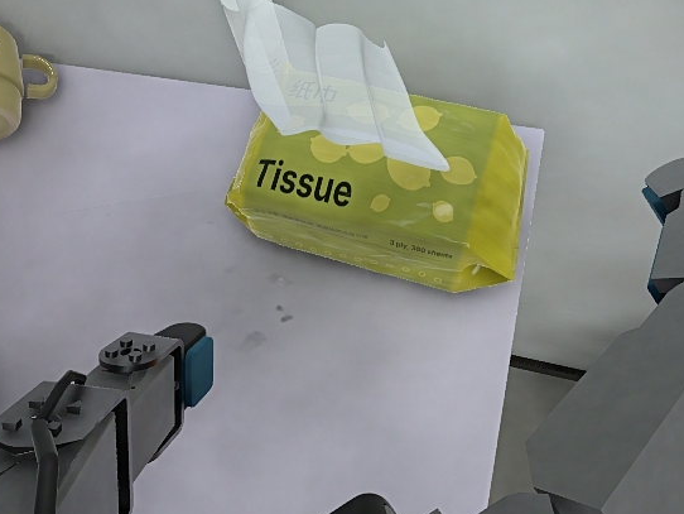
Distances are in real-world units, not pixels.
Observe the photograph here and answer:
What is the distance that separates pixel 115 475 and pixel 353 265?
0.27 m

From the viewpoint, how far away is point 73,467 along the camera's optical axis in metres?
0.12

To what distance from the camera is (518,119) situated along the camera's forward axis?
44.6 cm

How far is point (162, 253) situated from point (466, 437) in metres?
0.25

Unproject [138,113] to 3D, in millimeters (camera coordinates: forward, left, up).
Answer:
(488, 176, 124)

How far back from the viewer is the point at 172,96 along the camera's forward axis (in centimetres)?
49.1

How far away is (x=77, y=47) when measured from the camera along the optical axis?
501mm

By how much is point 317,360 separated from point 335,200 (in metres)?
0.11

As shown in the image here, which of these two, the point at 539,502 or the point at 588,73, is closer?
the point at 539,502

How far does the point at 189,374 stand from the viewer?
0.643ft

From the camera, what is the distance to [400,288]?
399 mm

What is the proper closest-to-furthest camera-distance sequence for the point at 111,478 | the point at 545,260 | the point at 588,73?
the point at 111,478 < the point at 588,73 < the point at 545,260

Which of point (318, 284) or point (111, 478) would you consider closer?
point (111, 478)

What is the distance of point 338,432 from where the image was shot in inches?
14.40

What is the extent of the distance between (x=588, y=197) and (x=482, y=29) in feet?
0.71

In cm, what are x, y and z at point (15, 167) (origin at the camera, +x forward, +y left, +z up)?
(48.0, 27.8, 7.6)

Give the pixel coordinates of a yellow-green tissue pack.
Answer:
(357, 227)

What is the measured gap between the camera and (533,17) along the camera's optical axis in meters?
0.35
